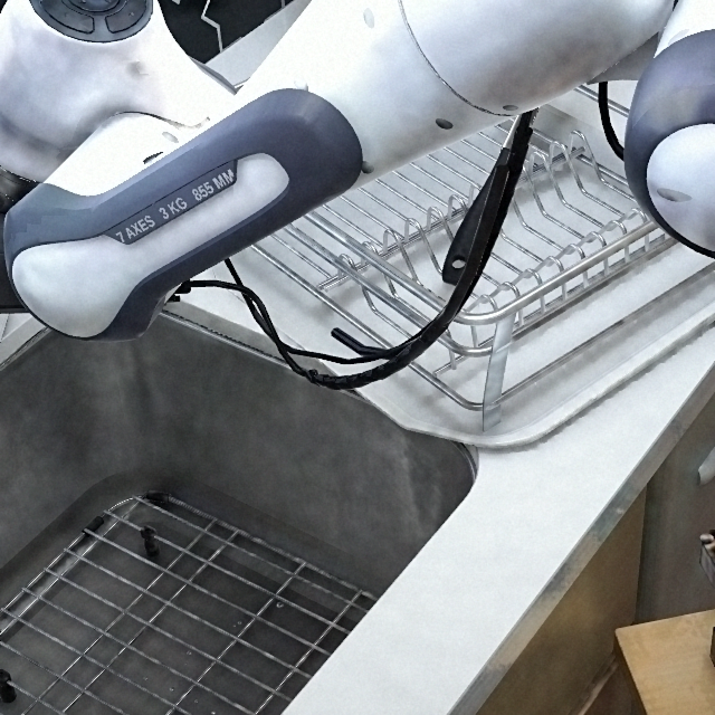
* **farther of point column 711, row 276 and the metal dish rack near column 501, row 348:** point column 711, row 276
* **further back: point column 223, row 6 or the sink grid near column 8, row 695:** point column 223, row 6
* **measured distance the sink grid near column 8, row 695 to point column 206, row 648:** 0.17m
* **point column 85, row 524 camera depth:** 1.41m
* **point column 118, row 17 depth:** 0.84m
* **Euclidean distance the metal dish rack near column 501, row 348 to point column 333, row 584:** 0.36m
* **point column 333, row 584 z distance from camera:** 1.34m
